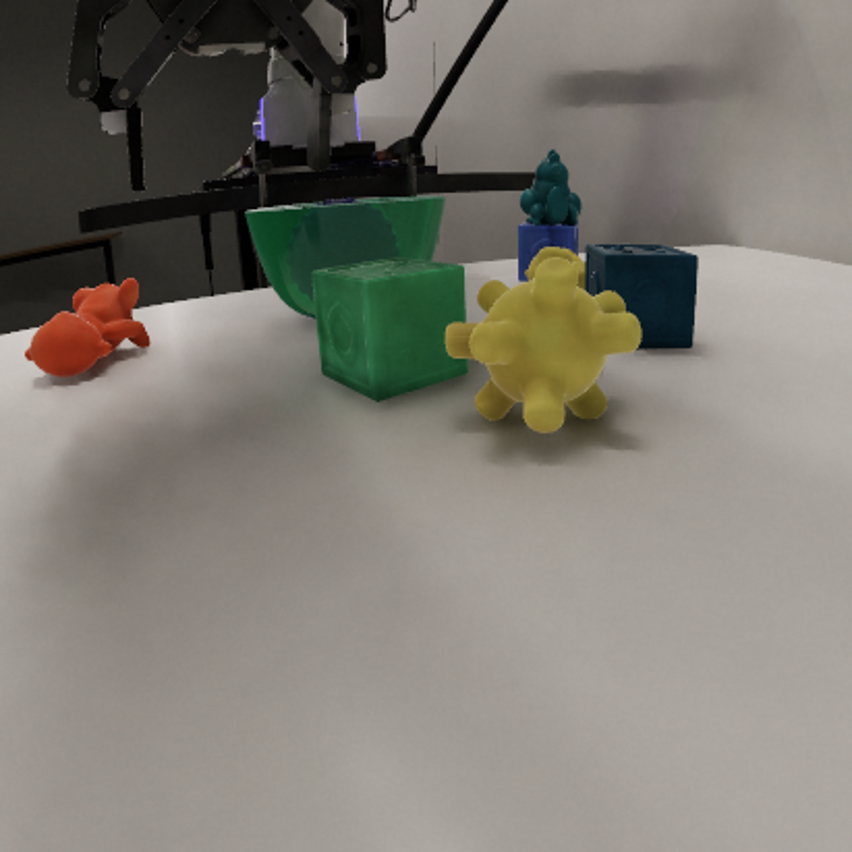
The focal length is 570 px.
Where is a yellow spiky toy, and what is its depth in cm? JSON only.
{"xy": [540, 332], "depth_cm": 19.2}
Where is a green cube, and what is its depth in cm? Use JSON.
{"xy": [394, 330], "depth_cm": 24.2}
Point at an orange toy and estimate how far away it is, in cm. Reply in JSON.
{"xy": [57, 353], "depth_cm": 26.4}
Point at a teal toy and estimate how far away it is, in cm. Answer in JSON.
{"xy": [554, 197], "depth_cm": 50.4}
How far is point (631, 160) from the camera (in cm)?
107.0
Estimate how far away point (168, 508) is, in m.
0.16
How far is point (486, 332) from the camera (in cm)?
18.5
